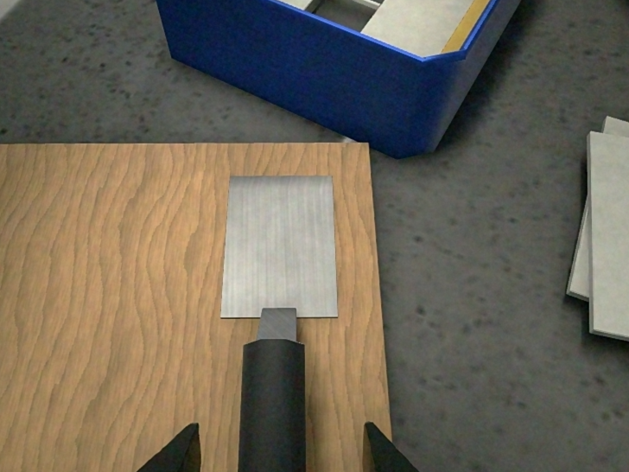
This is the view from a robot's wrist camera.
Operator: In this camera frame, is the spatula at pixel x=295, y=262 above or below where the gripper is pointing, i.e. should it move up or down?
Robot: up
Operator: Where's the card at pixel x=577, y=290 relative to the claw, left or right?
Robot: right
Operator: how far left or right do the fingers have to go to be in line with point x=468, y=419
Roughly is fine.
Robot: 5 centimetres right
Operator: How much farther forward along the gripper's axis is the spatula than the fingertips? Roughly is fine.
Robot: 7 centimetres
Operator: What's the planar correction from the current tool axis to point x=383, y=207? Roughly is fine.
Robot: 3 centimetres right, 2 centimetres up
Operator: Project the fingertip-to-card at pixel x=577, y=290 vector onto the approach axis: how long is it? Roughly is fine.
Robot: 6 centimetres
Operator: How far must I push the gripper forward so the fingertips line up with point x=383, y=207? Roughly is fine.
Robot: 9 centimetres
